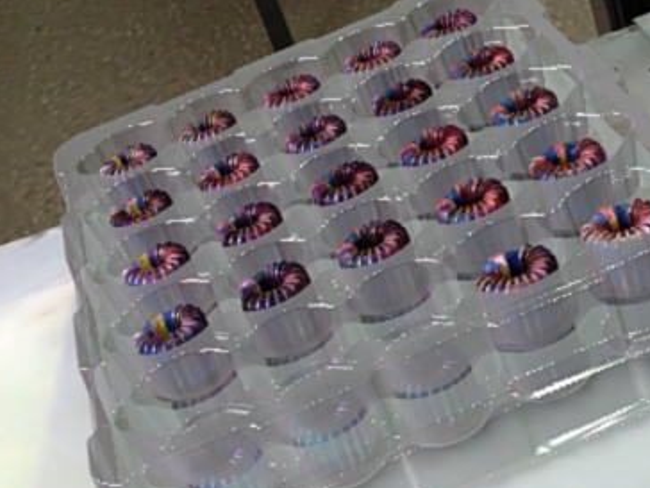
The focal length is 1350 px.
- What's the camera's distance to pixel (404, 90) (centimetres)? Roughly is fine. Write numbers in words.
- Sixty-four centimetres
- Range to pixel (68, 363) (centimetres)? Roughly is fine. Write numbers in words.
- Sixty-five centimetres
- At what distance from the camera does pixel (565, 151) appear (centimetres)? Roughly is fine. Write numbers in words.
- Fifty-five centimetres
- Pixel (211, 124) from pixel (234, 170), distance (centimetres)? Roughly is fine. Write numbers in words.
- Five centimetres
